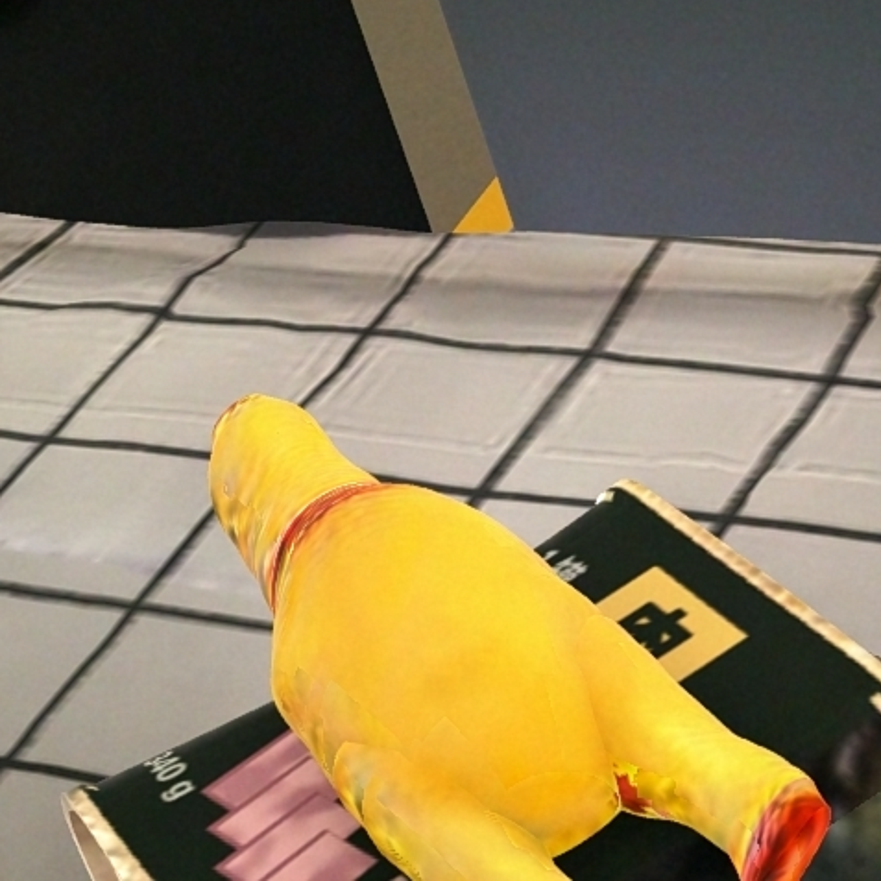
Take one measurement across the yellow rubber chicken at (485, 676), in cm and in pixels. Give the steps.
True span ≈ 4.0 cm
Edges: (363, 825), (564, 582)
Span in the image = √((564 - 363)² + (825 - 582)²) = 315 px
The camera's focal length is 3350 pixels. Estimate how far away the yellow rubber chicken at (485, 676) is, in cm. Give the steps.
Depth = focal length · true span / span in the image = 3350 · 4.0 / 315 = 42.5 cm
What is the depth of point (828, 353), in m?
0.57
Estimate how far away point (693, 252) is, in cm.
60.3
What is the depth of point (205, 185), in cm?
85.7
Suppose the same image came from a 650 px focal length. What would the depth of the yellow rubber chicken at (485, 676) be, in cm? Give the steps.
Depth = focal length · true span / span in the image = 650 · 4.0 / 315 = 8.3 cm
